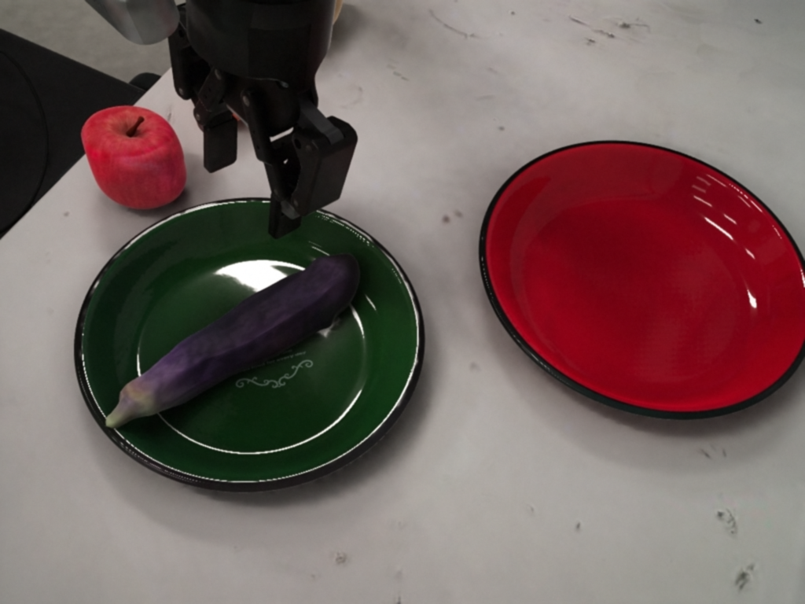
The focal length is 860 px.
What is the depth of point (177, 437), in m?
0.542
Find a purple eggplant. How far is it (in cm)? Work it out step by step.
Position in the image: (211, 359)
Edges: (111, 412), (360, 271)
Apparent span = √((360 - 111)² + (412 - 271)²) = 286 px
Actual span ≈ 18.7 cm
Distance from the camera = focal length × actual span / apparent span = 860 × 18.7 / 286 = 56.2 cm
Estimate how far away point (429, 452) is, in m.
0.557
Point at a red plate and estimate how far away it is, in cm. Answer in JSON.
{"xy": [615, 311], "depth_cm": 63.1}
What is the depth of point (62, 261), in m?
0.613
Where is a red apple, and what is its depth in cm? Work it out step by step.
Position in the image: (124, 167)
Edges: (119, 106), (153, 208)
Apparent span = √((153 - 119)² + (208 - 106)²) = 108 px
Actual span ≈ 7.6 cm
Distance from the camera = focal length × actual span / apparent span = 860 × 7.6 / 108 = 60.5 cm
